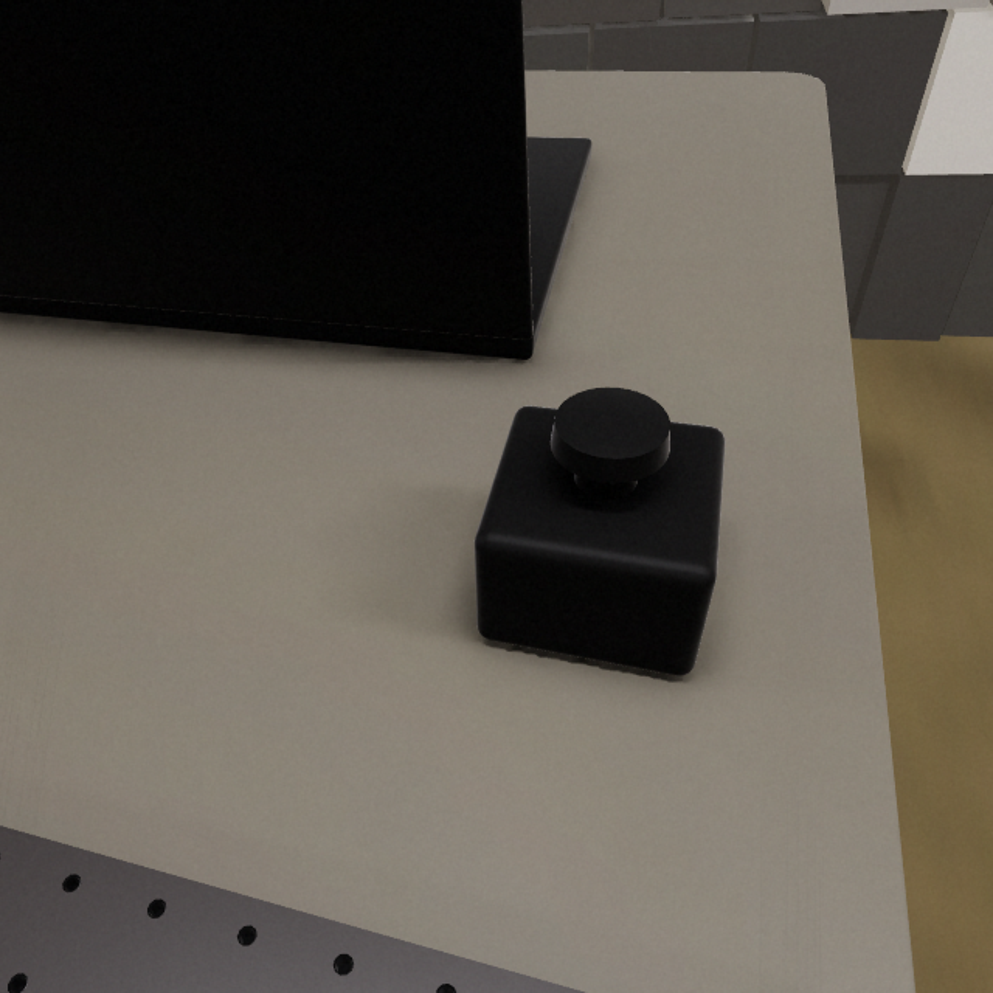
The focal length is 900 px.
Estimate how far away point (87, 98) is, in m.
0.398
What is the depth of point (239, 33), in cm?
35.1
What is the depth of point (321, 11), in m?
0.334
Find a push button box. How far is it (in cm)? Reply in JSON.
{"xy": [577, 515], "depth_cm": 30.8}
